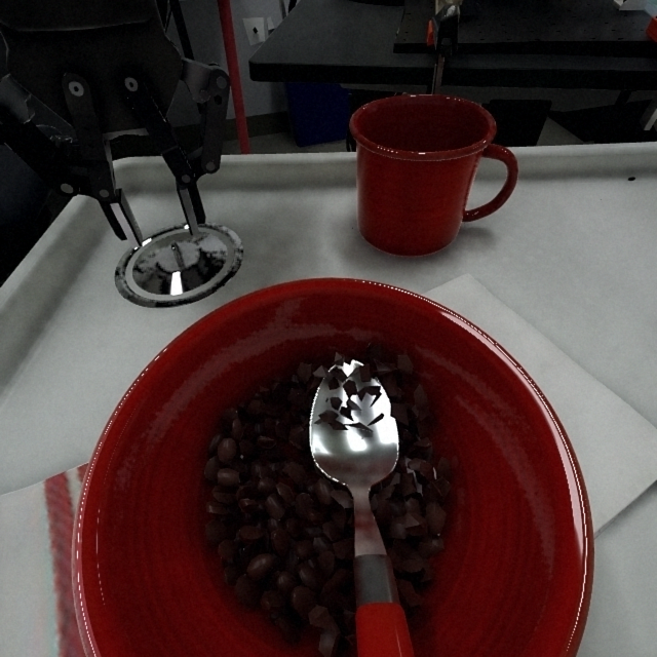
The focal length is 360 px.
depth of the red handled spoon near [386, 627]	4 in.
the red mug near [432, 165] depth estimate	8 in.
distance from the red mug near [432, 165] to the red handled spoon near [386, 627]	8 in.
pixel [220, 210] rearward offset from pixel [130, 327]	3 in.
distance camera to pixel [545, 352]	8 in.
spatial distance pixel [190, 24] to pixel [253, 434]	82 in.
